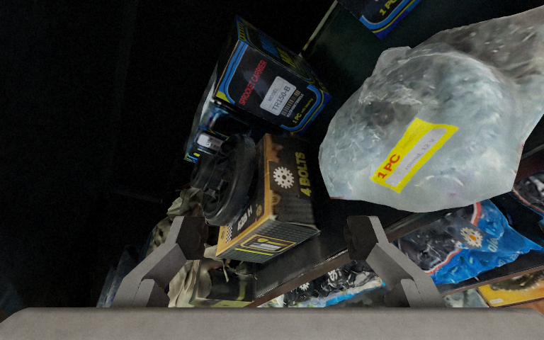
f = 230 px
Can you estimate how wide the black sprocket carrier box at (282, 74) actually is (centimetres)? Tell me briefly.
17.8 centimeters wide.
Range to the black sprocket carrier box at (282, 74) (centimetres)? Answer in a sentence.
It's roughly 28.5 centimeters from the lens.
Looking at this photo, what's the depth of the small black hub at (224, 173) (centimetres)? Answer in a sentence.
It's roughly 26.5 centimeters from the lens.
